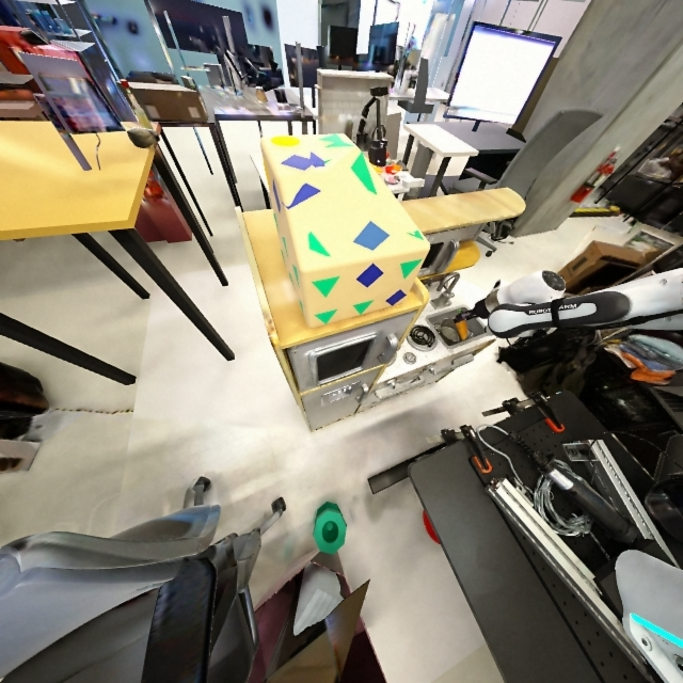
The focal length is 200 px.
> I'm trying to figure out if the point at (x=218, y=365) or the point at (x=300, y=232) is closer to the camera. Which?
Should be the point at (x=300, y=232).
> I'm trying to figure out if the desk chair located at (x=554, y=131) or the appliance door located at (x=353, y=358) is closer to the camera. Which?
Should be the appliance door.
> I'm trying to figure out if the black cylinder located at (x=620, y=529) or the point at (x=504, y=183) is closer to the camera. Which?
Should be the black cylinder located at (x=620, y=529).
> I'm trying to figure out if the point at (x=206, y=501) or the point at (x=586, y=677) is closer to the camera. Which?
Should be the point at (x=586, y=677).
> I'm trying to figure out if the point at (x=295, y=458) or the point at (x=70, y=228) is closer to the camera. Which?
Should be the point at (x=70, y=228).
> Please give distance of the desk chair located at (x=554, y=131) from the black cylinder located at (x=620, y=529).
My estimate is 2123 mm.
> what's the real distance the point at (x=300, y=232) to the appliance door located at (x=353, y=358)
About 298 mm, straight-line.
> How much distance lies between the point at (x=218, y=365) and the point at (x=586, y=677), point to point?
I get 1627 mm.
